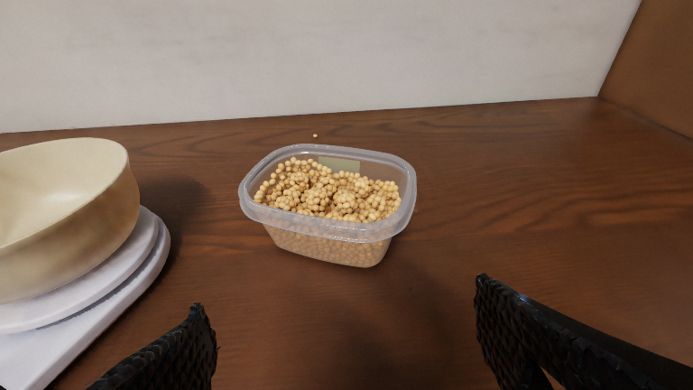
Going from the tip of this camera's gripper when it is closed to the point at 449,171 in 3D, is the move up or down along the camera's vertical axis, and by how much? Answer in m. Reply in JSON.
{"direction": "up", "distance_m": 0.071}

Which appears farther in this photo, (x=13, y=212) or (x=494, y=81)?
(x=494, y=81)

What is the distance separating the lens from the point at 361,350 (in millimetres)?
219

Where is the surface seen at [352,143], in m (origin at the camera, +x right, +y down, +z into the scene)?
(0.010, -0.085, 0.472)

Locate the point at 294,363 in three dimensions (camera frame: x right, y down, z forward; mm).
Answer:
(-39, 127, 213)

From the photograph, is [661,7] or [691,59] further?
[661,7]

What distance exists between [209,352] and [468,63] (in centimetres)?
60.1

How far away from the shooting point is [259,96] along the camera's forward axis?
0.545 meters

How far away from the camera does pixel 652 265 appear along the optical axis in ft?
0.880

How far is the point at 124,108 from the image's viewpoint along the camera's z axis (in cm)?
54.2

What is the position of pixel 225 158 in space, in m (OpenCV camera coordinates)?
(-0.193, -0.058, 0.450)

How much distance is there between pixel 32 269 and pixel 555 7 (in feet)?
2.441

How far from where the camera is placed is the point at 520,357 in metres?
0.066

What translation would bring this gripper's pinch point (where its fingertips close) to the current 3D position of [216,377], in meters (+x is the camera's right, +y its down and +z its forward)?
(-0.095, 0.096, 0.116)

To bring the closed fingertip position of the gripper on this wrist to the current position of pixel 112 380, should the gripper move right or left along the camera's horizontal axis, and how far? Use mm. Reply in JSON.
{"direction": "left", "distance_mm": 41}

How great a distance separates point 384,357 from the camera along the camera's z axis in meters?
0.214

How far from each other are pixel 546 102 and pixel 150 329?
730 mm

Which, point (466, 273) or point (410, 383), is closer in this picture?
point (410, 383)

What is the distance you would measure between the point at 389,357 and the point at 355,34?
48.7cm

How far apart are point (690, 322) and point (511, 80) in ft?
1.544

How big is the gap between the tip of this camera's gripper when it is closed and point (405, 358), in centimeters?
15.4

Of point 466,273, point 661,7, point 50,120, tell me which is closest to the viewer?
point 466,273

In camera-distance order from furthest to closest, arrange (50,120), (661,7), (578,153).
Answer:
(50,120), (661,7), (578,153)

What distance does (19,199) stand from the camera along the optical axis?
0.928 ft

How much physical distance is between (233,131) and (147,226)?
0.286 metres

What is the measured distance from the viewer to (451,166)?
0.410 m

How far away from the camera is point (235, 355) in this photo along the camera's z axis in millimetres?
219
